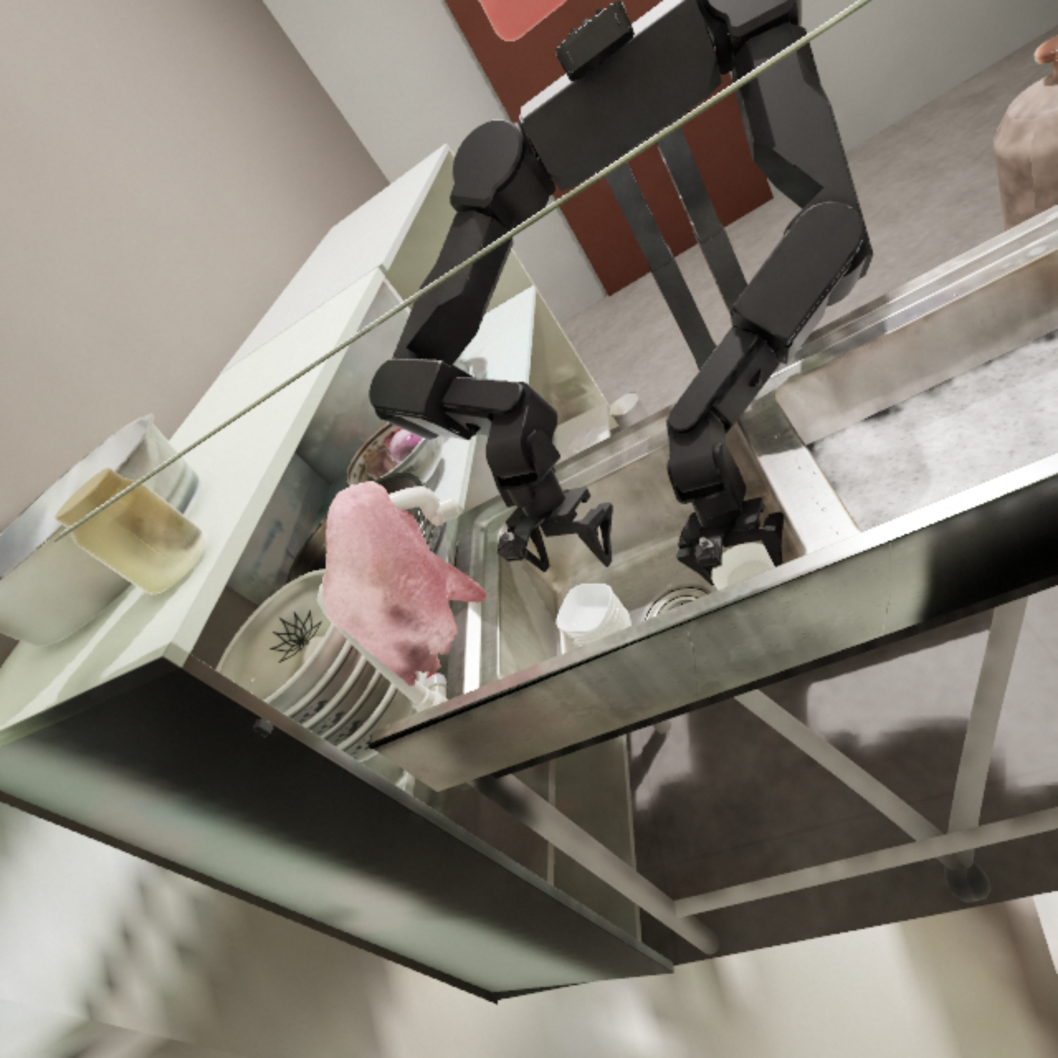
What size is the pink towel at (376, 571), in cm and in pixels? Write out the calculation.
Real size ≈ 18.0 cm
Endpoints: (327, 523), (451, 646)
Apparent size = √((451 - 327)² + (646 - 523)²) = 175 px
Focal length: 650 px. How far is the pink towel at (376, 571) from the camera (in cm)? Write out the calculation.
Depth = focal length × real size / apparent size = 650 × 18.0 / 175 = 66.9 cm
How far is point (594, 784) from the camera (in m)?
1.332
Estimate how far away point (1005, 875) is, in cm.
100.6
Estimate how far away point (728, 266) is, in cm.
116.2
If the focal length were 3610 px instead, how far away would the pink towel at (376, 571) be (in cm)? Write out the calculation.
Depth = focal length × real size / apparent size = 3610 × 18.0 / 175 = 371.3 cm
